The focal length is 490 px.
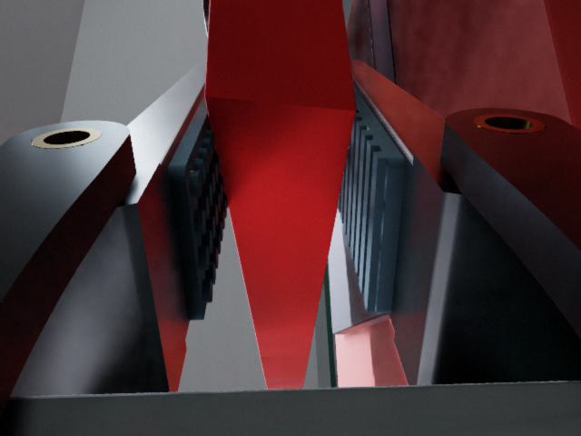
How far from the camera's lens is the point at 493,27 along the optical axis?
0.126 meters

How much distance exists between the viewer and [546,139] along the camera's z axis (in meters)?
0.042

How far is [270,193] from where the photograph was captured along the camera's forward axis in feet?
0.295

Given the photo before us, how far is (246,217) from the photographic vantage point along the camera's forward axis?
98 millimetres

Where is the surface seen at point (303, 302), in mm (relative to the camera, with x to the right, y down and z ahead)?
(4, 25, 148)

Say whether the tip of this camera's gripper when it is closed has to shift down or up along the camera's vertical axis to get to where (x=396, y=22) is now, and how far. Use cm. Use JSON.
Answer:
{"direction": "up", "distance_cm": 6.5}

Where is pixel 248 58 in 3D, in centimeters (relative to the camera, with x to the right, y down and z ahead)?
(-0.6, -2.3, 7.1)

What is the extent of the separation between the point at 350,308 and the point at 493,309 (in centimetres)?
27.6

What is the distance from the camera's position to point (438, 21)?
16.6 centimetres

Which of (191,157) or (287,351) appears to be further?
(287,351)

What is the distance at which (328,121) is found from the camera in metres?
0.072

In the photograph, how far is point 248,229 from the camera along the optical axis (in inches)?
4.05

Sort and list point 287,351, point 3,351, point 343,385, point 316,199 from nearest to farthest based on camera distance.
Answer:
1. point 3,351
2. point 316,199
3. point 287,351
4. point 343,385

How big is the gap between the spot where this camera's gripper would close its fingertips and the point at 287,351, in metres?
0.122

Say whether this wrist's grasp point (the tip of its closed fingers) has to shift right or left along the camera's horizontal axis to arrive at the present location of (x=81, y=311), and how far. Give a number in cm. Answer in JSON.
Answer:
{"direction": "left", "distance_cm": 1.7}

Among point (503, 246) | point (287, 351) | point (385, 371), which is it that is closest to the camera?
point (503, 246)

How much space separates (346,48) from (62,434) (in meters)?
0.068

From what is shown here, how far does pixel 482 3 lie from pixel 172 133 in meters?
0.105

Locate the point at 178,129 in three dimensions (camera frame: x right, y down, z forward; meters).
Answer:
(-0.015, -0.012, 0.065)

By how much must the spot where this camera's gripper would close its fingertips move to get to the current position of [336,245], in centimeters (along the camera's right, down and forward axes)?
(3.8, 4.4, 27.9)

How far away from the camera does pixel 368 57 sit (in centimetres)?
23.8

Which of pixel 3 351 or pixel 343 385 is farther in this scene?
pixel 343 385

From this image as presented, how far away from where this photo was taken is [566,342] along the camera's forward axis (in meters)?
0.051

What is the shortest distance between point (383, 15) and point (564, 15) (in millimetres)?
143

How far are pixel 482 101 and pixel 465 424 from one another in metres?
0.125

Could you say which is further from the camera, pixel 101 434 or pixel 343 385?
pixel 343 385
